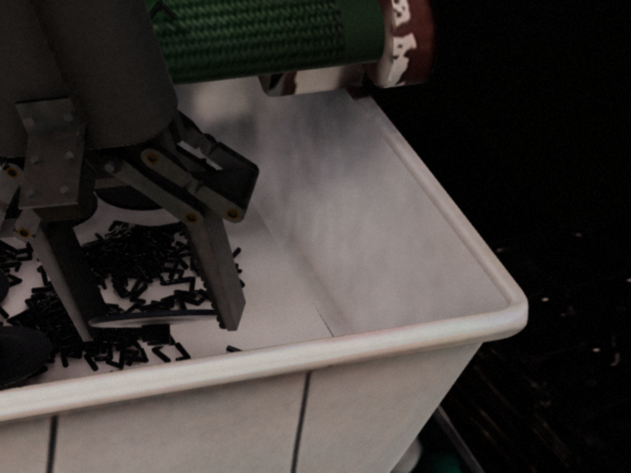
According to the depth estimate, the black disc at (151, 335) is eighty-nine centimetres from the camera.
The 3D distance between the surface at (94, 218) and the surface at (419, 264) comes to twenty-seven centimetres.
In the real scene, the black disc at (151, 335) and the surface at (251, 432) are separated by seven centimetres, point to point.
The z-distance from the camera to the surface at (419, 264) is one hundred centimetres.
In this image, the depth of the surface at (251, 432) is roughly ninety centimetres.
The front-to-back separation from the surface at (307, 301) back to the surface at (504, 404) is thirty centimetres.
